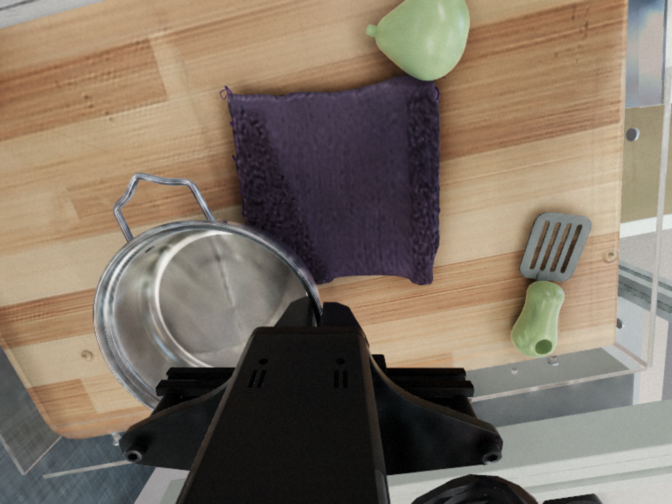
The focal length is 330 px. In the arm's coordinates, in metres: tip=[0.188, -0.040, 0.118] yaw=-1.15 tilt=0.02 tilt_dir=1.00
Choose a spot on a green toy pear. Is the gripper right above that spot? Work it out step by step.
Green toy pear: at (440, 32)
Going straight down, the gripper lands at: (325, 280)
Offset right in the picture ≈ 0.049 m
Offset up in the picture ≈ 0.120 m
Picture right, in the arm's axes = (cos(yaw), sin(yaw)) = (cos(-1.15), sin(-1.15)) = (0.408, -0.913)
Picture up, in the arm's axes = (-sin(yaw), cos(yaw)) = (0.913, 0.408)
Move = offset right × picture right + offset up × picture up = 0.049 × (0.408, -0.913) + 0.120 × (0.913, 0.408) = (0.130, 0.004) m
Target = tip + move = (0.188, -0.040) + (0.130, 0.004) = (0.318, -0.036) m
Length of the move = √(0.130² + 0.004²) = 0.130 m
Lined up (within 0.02 m)? 0.130 ≥ 0.02, so no
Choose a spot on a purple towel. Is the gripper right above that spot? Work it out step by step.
Purple towel: at (336, 181)
Going straight down, the gripper lands at: (325, 280)
Offset right in the picture ≈ 0.007 m
Offset up in the picture ≈ 0.060 m
Picture right, in the arm's axes = (cos(yaw), sin(yaw)) = (cos(-1.15), sin(-1.15)) = (0.408, -0.913)
Picture up, in the arm's axes = (-sin(yaw), cos(yaw)) = (0.913, 0.408)
Move = offset right × picture right + offset up × picture up = 0.007 × (0.408, -0.913) + 0.060 × (0.913, 0.408) = (0.058, 0.018) m
Target = tip + move = (0.188, -0.040) + (0.058, 0.018) = (0.246, -0.022) m
Length of the move = √(0.058² + 0.018²) = 0.061 m
Lined up (within 0.02 m)? 0.061 ≥ 0.02, so no
